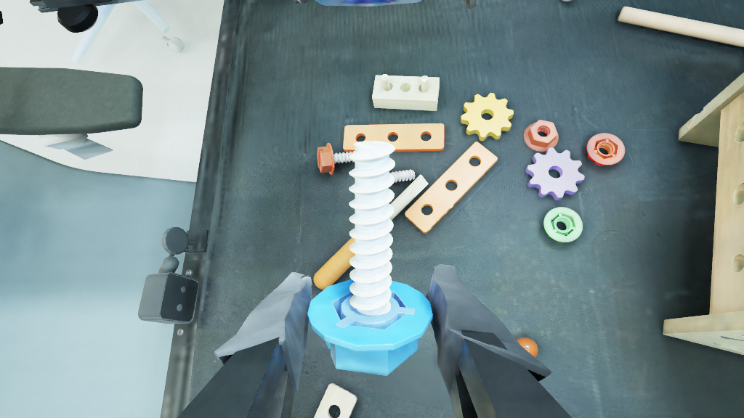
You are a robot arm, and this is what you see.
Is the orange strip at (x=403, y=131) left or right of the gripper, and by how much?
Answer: Right 35 mm
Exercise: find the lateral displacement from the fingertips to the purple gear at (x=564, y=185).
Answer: Right 189 mm
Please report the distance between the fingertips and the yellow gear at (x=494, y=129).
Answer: Around 348 mm
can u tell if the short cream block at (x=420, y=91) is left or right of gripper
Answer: Right
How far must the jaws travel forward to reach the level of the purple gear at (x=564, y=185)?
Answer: Around 252 mm
